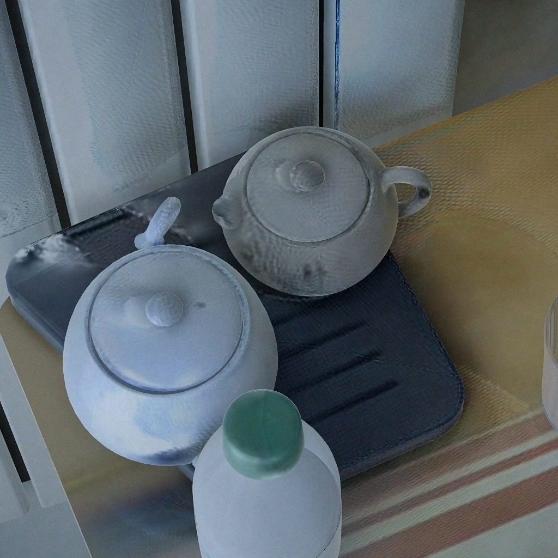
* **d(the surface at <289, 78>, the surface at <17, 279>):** 18.0 centimetres
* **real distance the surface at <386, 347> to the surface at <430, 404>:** 3.9 centimetres
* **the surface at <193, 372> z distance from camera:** 95.4 centimetres
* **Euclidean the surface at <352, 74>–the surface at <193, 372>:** 22.0 centimetres
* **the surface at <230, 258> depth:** 107.2 centimetres
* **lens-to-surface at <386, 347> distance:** 104.7 centimetres
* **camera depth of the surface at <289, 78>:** 106.7 centimetres
